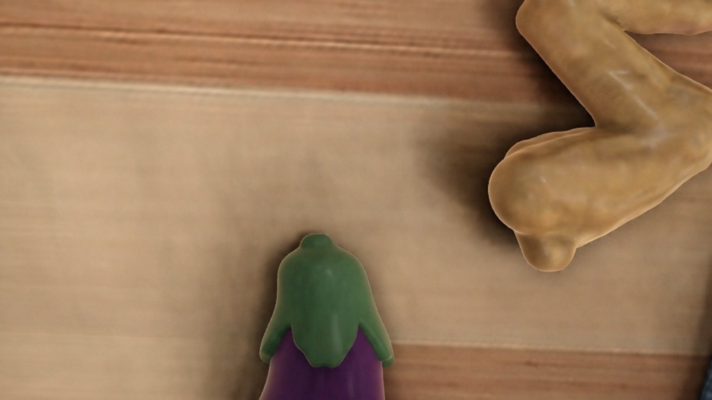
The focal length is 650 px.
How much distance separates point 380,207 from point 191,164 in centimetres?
4.6

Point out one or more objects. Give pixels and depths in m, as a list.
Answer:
- purple eggplant (339,328): 0.142 m
- yellow brown chicken wing (544,179): 0.133 m

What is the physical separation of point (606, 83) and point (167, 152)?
10.2cm

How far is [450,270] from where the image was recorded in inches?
6.14

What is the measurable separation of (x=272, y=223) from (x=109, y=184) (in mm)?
40

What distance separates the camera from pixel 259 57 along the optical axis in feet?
0.512

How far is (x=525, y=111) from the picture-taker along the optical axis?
157mm

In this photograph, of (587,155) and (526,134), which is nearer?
(587,155)

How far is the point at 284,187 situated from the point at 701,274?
0.103 meters

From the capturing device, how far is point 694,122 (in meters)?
0.140

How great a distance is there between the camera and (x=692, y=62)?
0.522 ft

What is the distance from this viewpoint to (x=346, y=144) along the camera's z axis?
0.156 m

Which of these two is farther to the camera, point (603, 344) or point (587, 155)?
point (603, 344)

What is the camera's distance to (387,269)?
0.156 meters

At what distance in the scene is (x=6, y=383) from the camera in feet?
0.500

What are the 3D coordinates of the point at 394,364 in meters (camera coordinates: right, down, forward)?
(0.009, 0.039, 0.155)

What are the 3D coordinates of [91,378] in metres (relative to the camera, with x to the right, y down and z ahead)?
(-0.062, 0.042, 0.153)
